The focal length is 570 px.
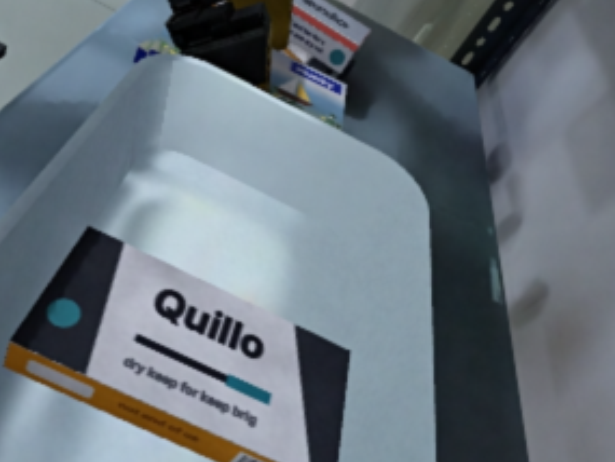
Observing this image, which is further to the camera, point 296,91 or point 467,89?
point 467,89

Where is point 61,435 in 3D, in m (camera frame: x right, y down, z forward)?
(-0.103, 0.084, 0.236)

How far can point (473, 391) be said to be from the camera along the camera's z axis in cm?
37.4

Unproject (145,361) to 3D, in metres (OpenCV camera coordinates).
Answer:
(-0.072, 0.056, 0.250)

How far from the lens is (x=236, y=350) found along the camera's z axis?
0.277 metres

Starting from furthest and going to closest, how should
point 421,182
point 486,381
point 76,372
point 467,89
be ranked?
point 467,89
point 421,182
point 486,381
point 76,372

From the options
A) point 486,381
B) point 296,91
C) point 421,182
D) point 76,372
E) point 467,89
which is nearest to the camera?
point 76,372

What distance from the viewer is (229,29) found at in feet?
1.158

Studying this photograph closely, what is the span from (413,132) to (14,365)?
42.6 centimetres

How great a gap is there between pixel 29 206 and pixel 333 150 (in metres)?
0.207

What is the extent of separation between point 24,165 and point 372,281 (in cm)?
21.7

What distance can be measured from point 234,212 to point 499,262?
0.235 m

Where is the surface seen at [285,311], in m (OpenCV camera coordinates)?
(-0.014, 0.046, 0.338)

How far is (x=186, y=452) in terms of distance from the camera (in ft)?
0.847

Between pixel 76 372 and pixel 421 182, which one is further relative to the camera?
pixel 421 182

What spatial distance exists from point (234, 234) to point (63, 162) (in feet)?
0.424

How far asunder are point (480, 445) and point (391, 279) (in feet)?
0.351

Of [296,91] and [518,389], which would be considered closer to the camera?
[518,389]

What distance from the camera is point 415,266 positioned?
0.331 metres

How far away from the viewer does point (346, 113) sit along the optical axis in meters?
0.530

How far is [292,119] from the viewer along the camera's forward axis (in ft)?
1.220

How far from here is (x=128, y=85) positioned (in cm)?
30.8

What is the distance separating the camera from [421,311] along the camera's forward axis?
0.302 meters
